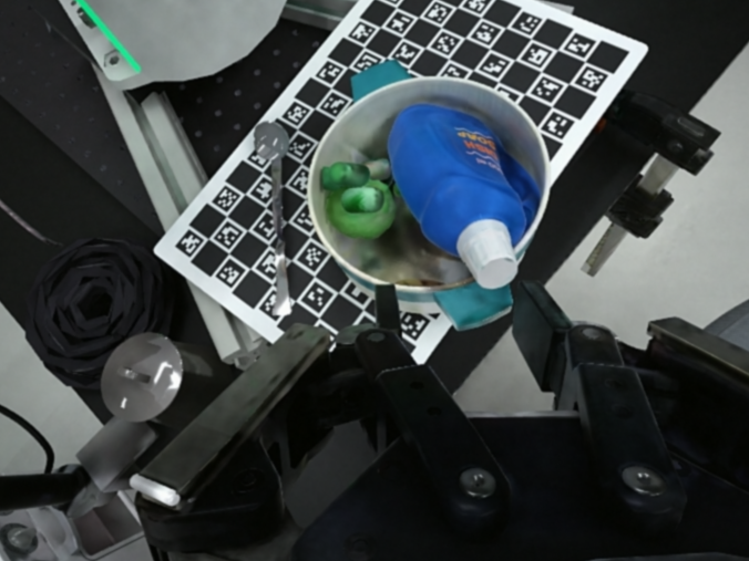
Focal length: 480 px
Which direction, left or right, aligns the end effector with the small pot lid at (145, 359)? Left.
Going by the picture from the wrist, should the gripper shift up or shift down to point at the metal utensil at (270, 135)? Up.
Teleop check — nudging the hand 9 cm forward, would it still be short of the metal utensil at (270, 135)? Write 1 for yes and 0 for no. 1
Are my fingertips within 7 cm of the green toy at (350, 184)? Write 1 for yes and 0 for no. 0
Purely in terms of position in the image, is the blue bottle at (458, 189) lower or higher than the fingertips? Higher.
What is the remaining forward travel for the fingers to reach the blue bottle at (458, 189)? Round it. About 6 cm.
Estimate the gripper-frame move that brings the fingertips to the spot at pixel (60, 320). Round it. 27 cm to the left, 9 cm down and 17 cm forward.
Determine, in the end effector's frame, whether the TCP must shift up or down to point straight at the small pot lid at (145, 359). Down.
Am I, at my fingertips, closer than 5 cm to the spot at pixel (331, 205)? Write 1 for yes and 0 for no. 0
